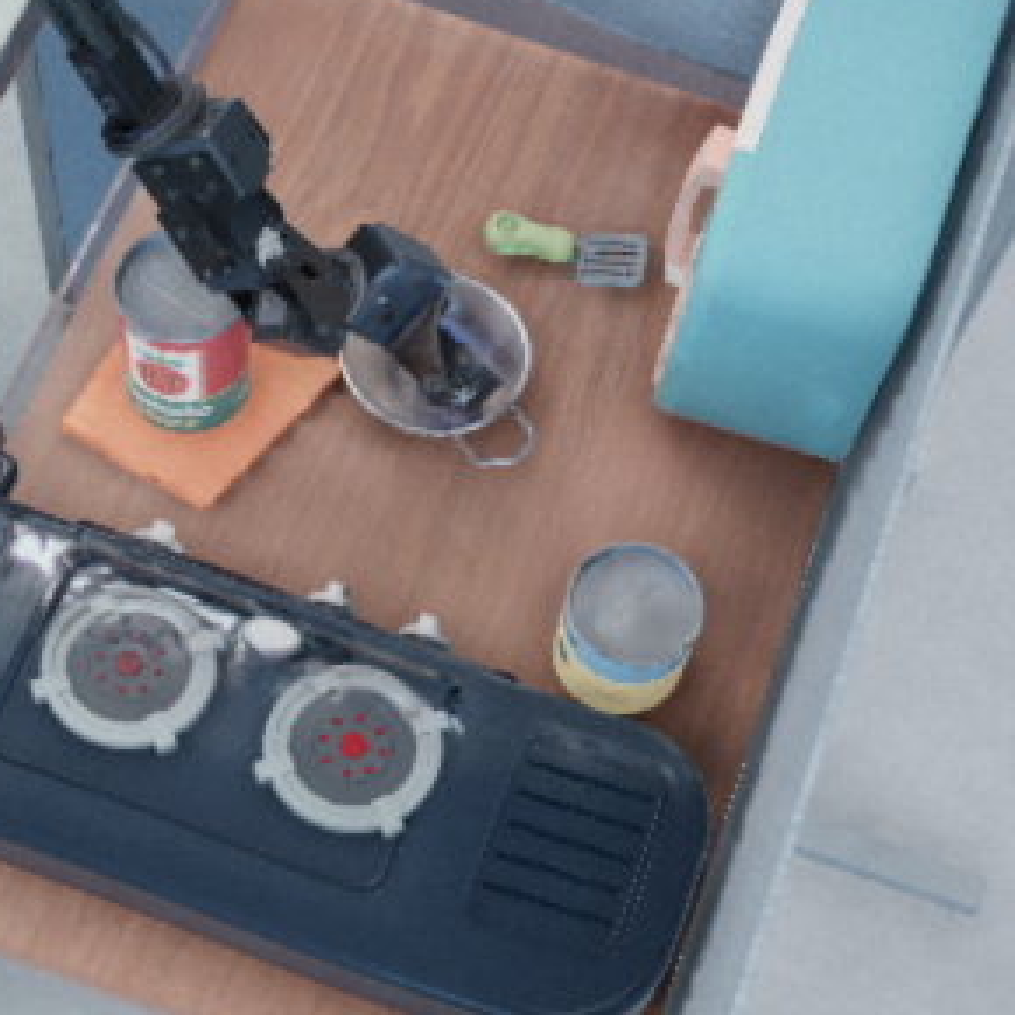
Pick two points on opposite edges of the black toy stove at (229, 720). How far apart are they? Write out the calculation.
Physical size ≈ 16.7 cm
Edges: (158, 920), (277, 588)
Size in pixels = √((277 − 158)² + (920 − 588)²) = 353 px
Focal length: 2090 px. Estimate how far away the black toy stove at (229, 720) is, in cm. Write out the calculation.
Depth = focal length × physical size / size in pixels = 2090 × 16.7 / 353 = 98.9 cm
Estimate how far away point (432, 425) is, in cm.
107.3
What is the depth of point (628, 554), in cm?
100.0
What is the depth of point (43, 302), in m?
1.892
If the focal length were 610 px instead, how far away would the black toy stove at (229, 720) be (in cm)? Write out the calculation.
Depth = focal length × physical size / size in pixels = 610 × 16.7 / 353 = 28.9 cm
